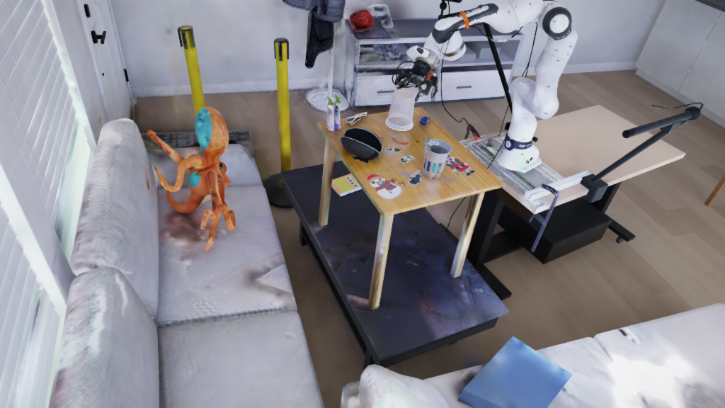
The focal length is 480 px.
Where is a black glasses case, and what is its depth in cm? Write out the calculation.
Position in the image: (366, 144)
Opposite edges: (356, 155), (367, 129)
Size in the image = √((367 − 356)² + (155 − 129)²) = 28 px
Real size ≈ 10.7 cm
Distance = focal length × real size ÷ size in the image = 480 × 10.7 ÷ 28 = 183.4 cm
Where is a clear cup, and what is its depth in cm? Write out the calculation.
Position in the image: (406, 100)
Opposite edges: (399, 130), (402, 88)
Size in the image = √((402 − 399)² + (130 − 88)²) = 42 px
Real size ≈ 16.9 cm
Distance = focal length × real size ÷ size in the image = 480 × 16.9 ÷ 42 = 193.1 cm
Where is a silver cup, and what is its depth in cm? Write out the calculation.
Position in the image: (430, 171)
Opposite edges: (425, 177), (440, 140)
Size in the image = √((440 − 425)² + (177 − 140)²) = 40 px
Real size ≈ 14.4 cm
Distance = focal length × real size ÷ size in the image = 480 × 14.4 ÷ 40 = 172.8 cm
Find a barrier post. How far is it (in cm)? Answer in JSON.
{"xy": [284, 114], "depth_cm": 276.4}
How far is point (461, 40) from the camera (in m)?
1.93
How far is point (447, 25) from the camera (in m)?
1.86
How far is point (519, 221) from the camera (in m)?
2.75
